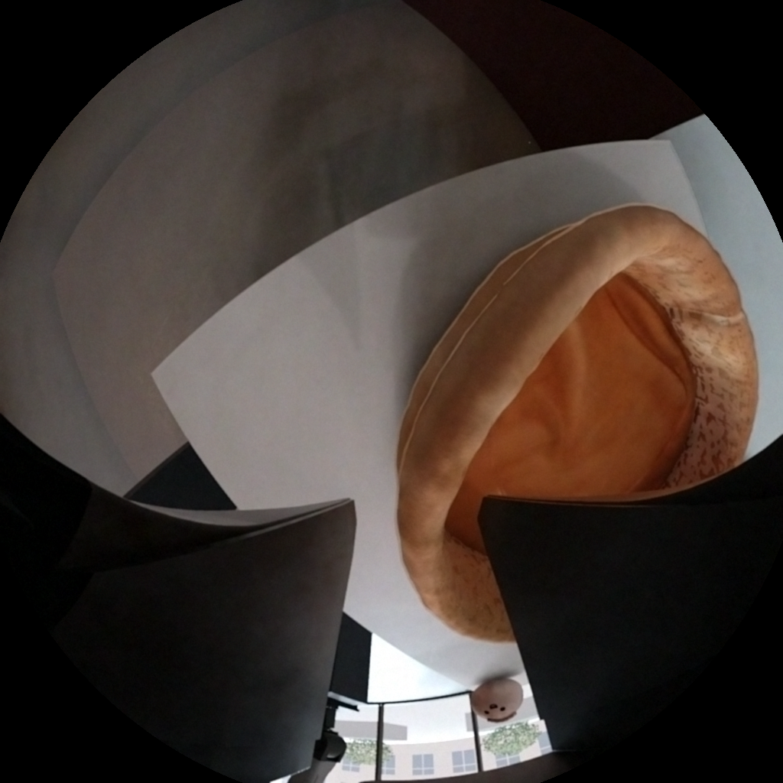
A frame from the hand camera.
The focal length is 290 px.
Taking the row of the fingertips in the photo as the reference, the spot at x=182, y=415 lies above it.
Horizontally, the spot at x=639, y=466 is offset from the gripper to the right.
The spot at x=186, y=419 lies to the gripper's left.
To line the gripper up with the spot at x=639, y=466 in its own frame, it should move 0.166 metres to the right and 0.038 metres down.
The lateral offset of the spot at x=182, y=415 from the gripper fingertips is 0.140 metres to the left.
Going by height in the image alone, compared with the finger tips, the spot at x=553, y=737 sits lower.
